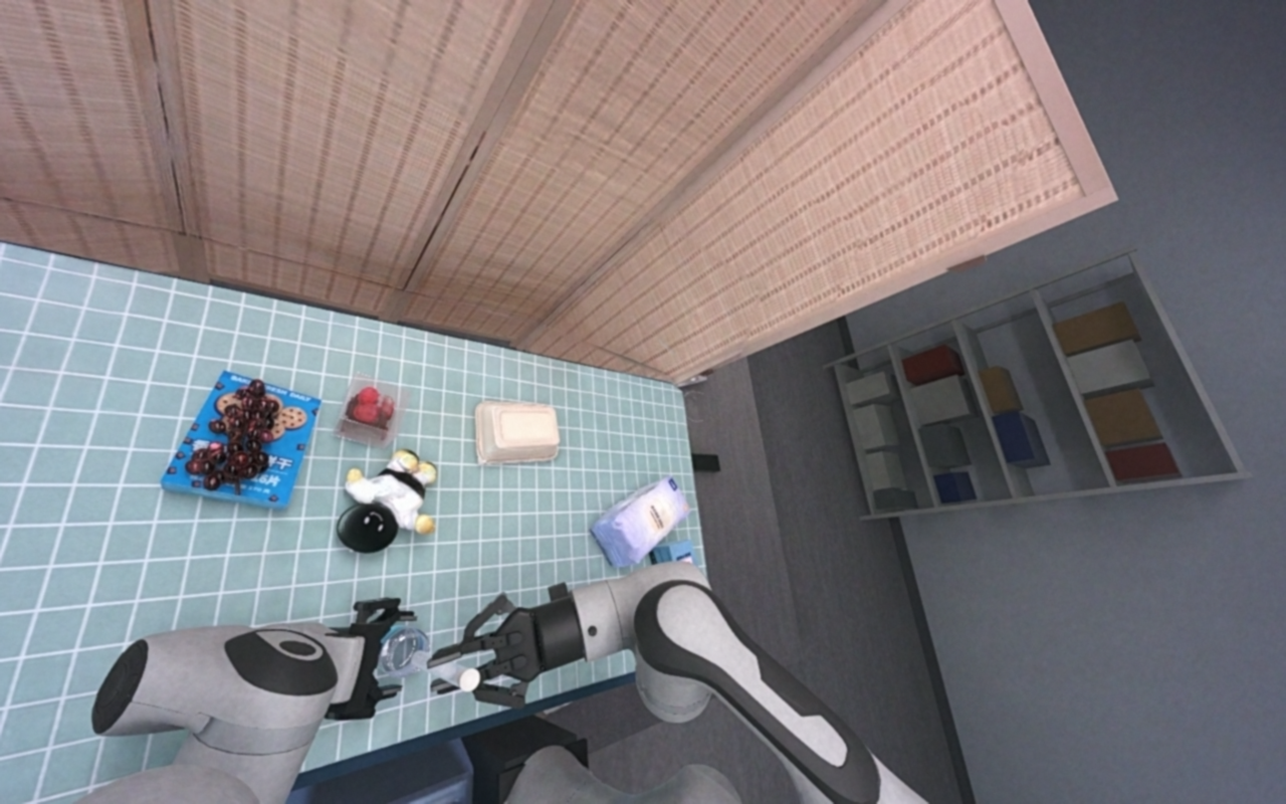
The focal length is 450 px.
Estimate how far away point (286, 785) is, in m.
0.401
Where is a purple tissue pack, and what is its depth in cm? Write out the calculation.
Location: (646, 509)
Edges: (600, 550), (684, 497)
Span in the image = sqrt((684 - 600)^2 + (550 - 497)^2) = 99 px
Real span: about 22.8 cm
Depth = focal length * real span / span in the image = 450 * 22.8 / 99 = 103.6 cm
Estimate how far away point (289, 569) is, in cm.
66.3
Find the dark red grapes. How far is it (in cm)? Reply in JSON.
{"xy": [241, 462], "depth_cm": 59.4}
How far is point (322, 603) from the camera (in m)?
0.674
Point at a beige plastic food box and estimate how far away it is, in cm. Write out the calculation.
Location: (517, 441)
Edges: (478, 432), (558, 432)
Span in the image = 558 - 478 = 80 px
Real span: about 15.9 cm
Depth = focal length * real span / span in the image = 450 * 15.9 / 80 = 89.4 cm
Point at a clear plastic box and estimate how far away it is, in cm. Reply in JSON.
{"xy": [378, 411], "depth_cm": 70.5}
